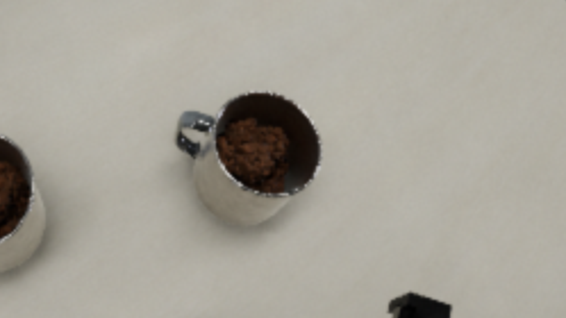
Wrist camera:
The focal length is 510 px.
Would a 20 cm slot accommodate the steel mug at (x=253, y=210) widthwise?
Answer:
Yes
Find the distance between the steel mug at (x=253, y=210) and the camera. Give it in cm. Digits only.
Answer:
36.8
